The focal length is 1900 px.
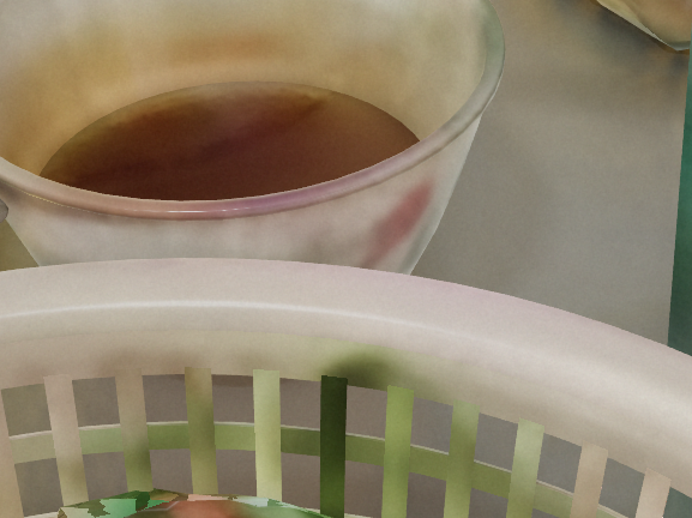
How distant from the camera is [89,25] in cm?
51.9

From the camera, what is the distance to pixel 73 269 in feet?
1.16

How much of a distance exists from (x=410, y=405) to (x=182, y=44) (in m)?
0.22

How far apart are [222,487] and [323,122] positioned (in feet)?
0.38

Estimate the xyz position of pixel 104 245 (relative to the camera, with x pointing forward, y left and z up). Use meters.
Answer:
(0.432, 0.054, 0.003)

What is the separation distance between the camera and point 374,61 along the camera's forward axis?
0.52m

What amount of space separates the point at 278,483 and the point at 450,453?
0.115ft

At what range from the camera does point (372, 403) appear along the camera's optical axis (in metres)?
0.48

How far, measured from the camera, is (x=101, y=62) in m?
0.52

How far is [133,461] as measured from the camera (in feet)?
1.17

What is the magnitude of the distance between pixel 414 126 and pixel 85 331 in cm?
18.5

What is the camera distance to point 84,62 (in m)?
0.52

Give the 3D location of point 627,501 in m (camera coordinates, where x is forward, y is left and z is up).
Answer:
(0.444, -0.066, -0.057)

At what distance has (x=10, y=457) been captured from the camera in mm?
355

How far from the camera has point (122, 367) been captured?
0.35 meters

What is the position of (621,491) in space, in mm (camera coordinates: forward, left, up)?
(447, -65, -55)
